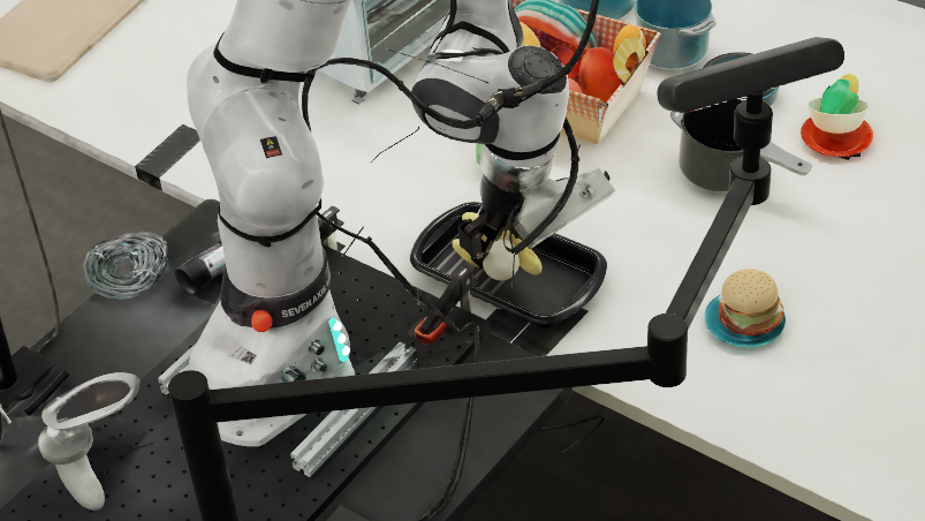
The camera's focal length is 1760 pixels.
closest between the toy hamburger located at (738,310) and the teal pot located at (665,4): toy hamburger
